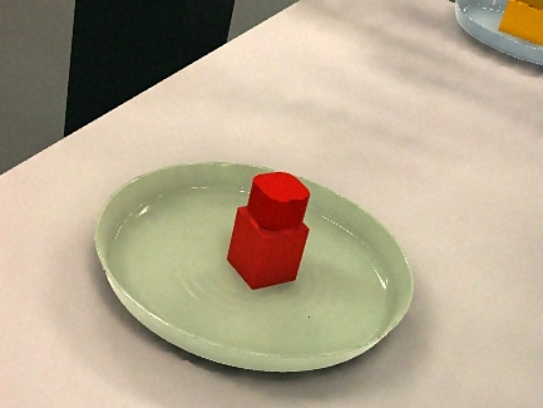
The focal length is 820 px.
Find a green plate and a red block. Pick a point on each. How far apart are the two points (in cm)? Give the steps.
Green plate: at (153, 245), depth ≈ 47.0 cm
Red block: at (271, 207), depth ≈ 43.4 cm
Offset across the image ≈ 7.3 cm
Depth offset = 47.0 − 43.4 = 3.6 cm
Total distance = √(offset across the image² + depth offset²) = √(7.3² + 3.6²) = 8.1 cm
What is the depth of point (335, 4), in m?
0.912
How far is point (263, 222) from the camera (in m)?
0.441
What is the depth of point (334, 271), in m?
0.496
